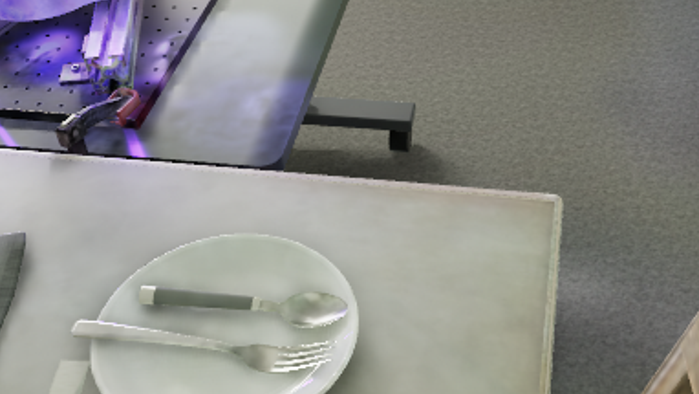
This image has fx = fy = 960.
[request] how far away is the silver fork located at [90, 330] from the camera in this shot
No need to be exact.
[reply] 2 feet
[request] The surface at [451, 131] — depth? No need to be exact.
[reply] 7 feet
[request] Tell me the distance between the camera and the surface at [641, 151]. No need to be exact.
[reply] 7 feet
[request] What is the depth value of the surface at [449, 145]? No need to be exact.
[reply] 7 feet
